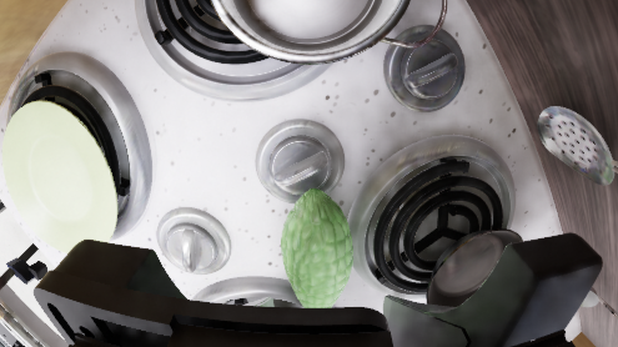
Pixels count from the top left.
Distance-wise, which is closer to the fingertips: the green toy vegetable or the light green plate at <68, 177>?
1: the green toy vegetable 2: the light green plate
1

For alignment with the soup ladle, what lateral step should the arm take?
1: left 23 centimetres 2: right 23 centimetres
2

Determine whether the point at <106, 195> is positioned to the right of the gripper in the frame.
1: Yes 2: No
2

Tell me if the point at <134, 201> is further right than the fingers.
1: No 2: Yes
1

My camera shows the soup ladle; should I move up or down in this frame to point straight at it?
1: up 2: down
2

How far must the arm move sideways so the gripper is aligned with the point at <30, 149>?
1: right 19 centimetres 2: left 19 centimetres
2

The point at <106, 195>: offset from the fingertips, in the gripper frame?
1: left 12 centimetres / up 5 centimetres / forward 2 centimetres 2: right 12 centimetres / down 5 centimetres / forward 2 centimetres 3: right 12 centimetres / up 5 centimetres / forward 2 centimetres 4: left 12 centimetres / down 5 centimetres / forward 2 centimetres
1

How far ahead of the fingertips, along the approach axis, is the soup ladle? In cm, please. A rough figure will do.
1 centimetre

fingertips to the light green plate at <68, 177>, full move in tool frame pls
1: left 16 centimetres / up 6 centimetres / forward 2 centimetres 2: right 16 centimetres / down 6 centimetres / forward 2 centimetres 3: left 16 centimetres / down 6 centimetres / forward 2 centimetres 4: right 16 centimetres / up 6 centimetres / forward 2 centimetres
1

